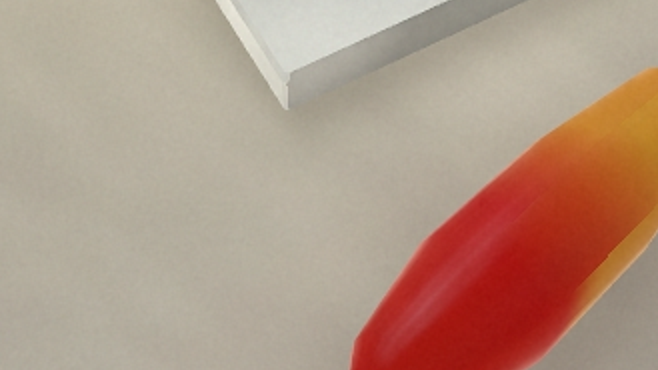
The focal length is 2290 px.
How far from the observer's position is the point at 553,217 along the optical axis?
331 millimetres

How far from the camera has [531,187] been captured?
1.098 feet

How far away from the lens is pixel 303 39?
376 millimetres

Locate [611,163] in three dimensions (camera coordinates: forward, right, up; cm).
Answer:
(33.9, 4.1, 0.3)

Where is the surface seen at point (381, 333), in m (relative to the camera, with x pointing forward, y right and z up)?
(0.321, 0.007, -0.021)

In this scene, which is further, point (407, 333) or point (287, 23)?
point (287, 23)

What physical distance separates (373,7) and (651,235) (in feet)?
0.21

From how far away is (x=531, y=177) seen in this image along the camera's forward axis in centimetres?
33.6

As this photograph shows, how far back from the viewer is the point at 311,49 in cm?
37.4

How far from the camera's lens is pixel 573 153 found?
1.114ft

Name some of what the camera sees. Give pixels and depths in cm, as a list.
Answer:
- red yellow screwdriver handle (623,169): 33.9 cm

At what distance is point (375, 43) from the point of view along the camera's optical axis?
1.233 feet

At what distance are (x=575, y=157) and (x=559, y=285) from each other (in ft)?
0.07

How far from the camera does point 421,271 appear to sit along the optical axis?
0.33 m

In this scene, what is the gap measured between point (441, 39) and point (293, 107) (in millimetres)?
28

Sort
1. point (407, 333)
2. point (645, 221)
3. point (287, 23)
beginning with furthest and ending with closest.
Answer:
point (287, 23), point (645, 221), point (407, 333)

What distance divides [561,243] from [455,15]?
6.5 centimetres
